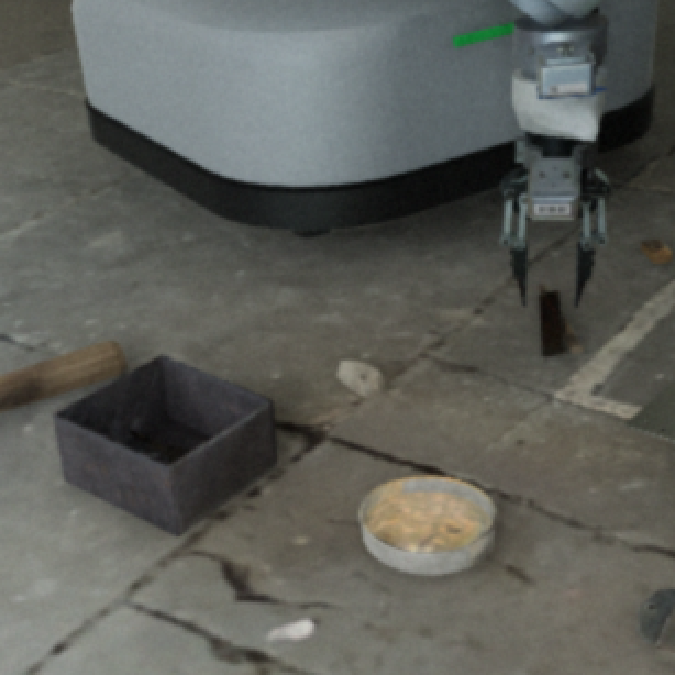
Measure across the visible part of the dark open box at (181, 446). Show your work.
True size ≈ 15.0 cm
Edges: (83, 397), (254, 483)
Size in pixels = √((254 − 83)² + (483 − 397)²) = 191 px
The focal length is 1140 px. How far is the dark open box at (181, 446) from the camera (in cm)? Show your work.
Distance from the camera = focal length × true size ÷ size in pixels = 1140 × 15.0 ÷ 191 = 89.5 cm
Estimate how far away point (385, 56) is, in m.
1.082
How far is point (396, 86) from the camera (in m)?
1.099
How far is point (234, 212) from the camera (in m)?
1.184
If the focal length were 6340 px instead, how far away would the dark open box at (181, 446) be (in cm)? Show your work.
Distance from the camera = focal length × true size ÷ size in pixels = 6340 × 15.0 ÷ 191 = 497.9 cm
